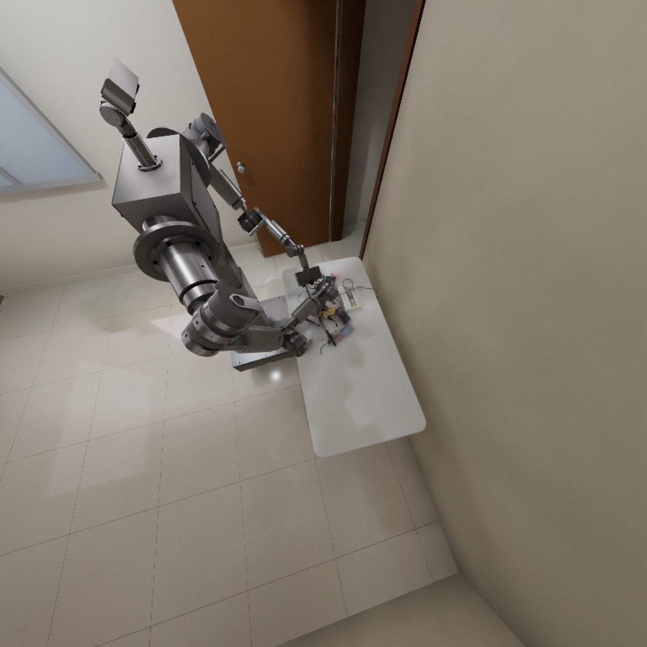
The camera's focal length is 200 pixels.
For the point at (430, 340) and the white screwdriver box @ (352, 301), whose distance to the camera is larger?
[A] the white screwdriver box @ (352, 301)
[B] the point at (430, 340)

A

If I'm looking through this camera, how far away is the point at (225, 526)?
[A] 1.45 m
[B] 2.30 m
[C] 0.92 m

A

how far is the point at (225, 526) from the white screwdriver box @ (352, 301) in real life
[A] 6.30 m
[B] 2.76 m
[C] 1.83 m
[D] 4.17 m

C

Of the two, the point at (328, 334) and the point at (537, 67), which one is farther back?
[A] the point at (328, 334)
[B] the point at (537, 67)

A

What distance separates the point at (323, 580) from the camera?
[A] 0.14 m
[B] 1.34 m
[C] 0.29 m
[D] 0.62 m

B

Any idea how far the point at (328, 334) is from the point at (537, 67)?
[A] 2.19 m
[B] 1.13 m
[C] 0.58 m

B

